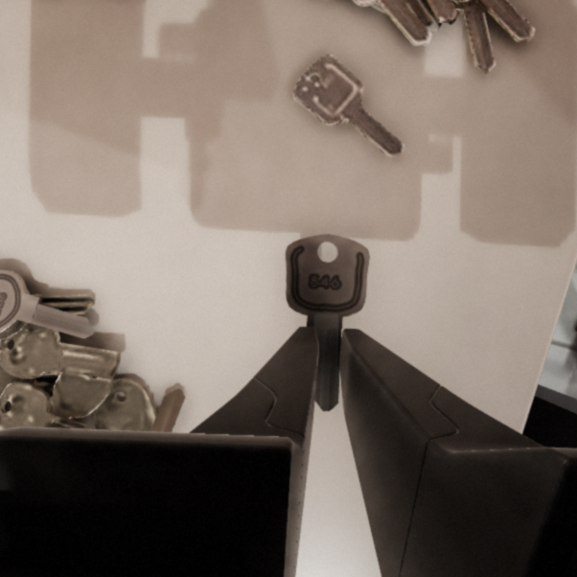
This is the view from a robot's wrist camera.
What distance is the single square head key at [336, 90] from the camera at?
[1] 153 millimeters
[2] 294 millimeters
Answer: 1
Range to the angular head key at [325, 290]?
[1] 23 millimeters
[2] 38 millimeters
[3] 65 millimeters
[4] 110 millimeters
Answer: 4
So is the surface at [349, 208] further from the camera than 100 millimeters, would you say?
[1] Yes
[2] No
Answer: 1
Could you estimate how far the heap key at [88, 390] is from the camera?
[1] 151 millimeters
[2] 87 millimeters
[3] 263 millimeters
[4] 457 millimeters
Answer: 1
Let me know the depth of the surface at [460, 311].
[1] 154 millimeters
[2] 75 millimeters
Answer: 1
